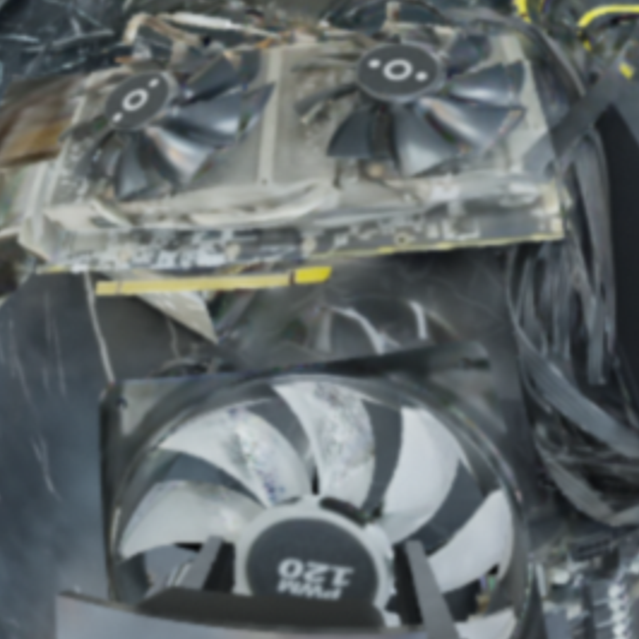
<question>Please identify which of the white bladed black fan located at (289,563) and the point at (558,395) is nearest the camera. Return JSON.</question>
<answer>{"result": "white bladed black fan located at (289,563)"}</answer>
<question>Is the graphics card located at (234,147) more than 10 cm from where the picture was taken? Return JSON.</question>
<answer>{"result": true}</answer>
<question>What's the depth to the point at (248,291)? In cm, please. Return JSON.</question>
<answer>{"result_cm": 24.1}</answer>
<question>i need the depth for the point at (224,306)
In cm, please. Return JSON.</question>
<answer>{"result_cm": 22.2}</answer>
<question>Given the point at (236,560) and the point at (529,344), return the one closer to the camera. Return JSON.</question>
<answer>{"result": "point at (236,560)"}</answer>
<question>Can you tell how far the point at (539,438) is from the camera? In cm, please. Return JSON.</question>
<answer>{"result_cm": 19.7}</answer>
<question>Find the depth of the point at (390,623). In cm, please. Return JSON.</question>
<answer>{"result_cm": 12.2}</answer>
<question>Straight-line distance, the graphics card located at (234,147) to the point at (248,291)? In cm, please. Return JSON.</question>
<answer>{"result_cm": 7.9}</answer>
